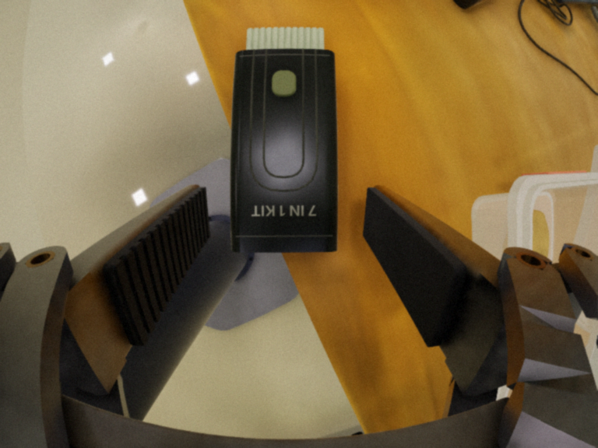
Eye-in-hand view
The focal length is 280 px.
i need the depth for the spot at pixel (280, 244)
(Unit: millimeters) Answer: 112 mm
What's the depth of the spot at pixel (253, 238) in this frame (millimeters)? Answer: 111 mm
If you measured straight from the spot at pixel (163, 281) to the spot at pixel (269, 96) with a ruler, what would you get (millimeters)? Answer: 84 mm
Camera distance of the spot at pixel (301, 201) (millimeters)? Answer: 110 mm
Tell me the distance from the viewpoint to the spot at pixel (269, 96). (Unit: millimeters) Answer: 106 mm
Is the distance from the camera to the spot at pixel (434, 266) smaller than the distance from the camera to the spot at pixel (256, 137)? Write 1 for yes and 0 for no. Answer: 1
